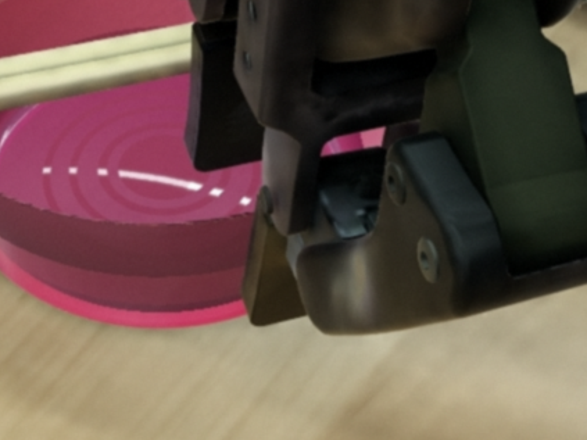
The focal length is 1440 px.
Estimate depth: the spot at pixel (x=454, y=274). Close to 15.1 cm.
Roughly how much farther back than the spot at pixel (x=385, y=213) is the spot at pixel (x=304, y=368)? Around 14.3 cm deeper.
Where along the depth axis is the spot at pixel (x=335, y=343), counting from the camera? It's roughly 31.5 cm from the lens.
Estimate the camera's range to the spot at pixel (x=281, y=343). About 31.4 cm from the camera.
Depth to the spot at pixel (x=219, y=0), please. It's about 22.9 cm away.
What is the Euclidean distance between the spot at pixel (x=219, y=0) and the spot at pixel (x=335, y=343)? The distance is about 10.8 cm.
what is distance between the spot at pixel (x=454, y=393) and the spot at pixel (x=304, y=368) The distance is about 3.2 cm.
